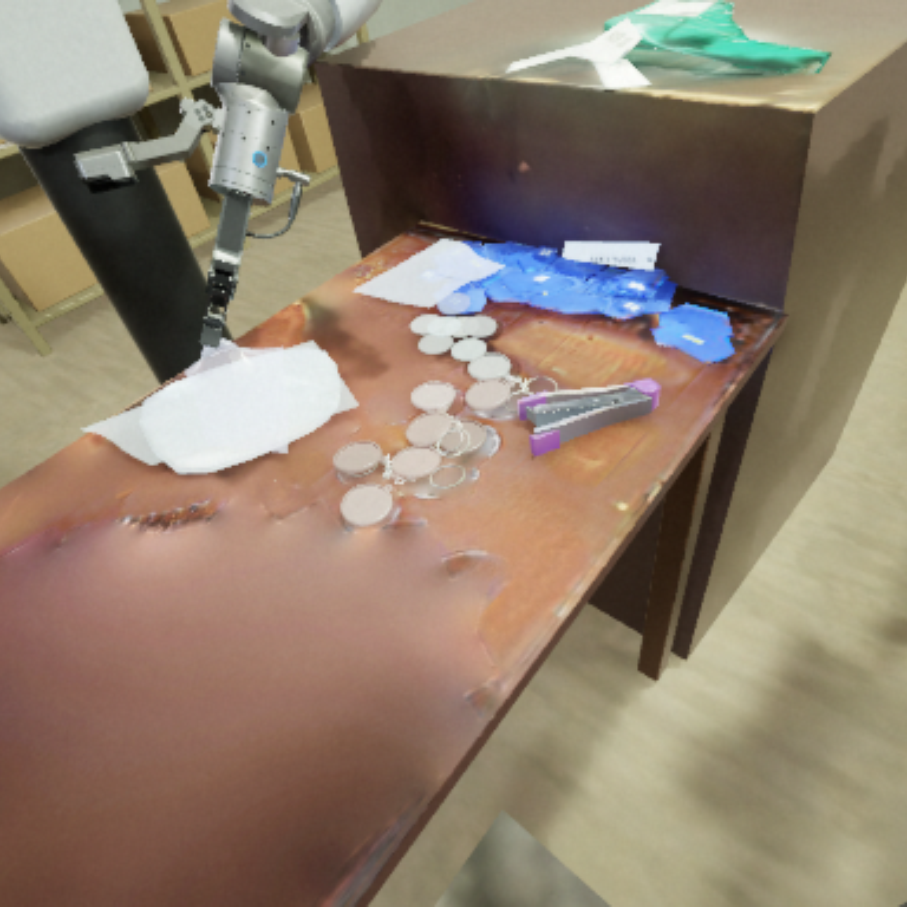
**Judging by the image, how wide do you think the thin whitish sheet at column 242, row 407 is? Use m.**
Approximately 0.091 m

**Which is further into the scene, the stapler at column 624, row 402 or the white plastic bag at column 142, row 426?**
The white plastic bag

